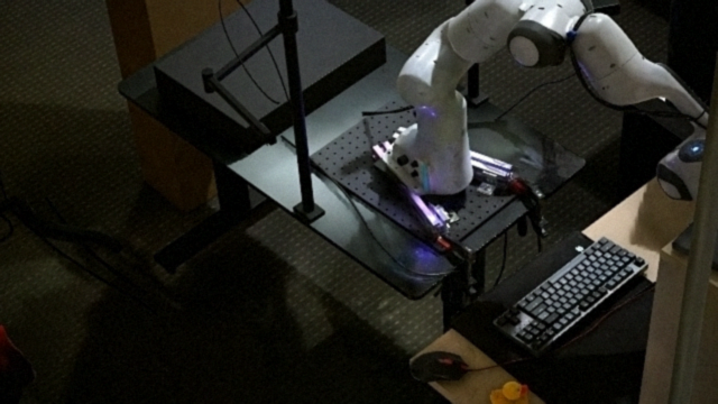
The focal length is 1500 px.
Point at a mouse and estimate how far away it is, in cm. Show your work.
Pixel: (439, 361)
Endpoints: (409, 367), (467, 365)
Span in pixels = sqrt((467 - 409)^2 + (367 - 365)^2) = 58 px
Actual span ≈ 12.0 cm
Depth = focal length * actual span / span in pixels = 1500 * 12.0 / 58 = 310.3 cm
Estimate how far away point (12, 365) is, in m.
3.928
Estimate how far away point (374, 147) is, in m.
3.568
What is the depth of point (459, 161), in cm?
339.9
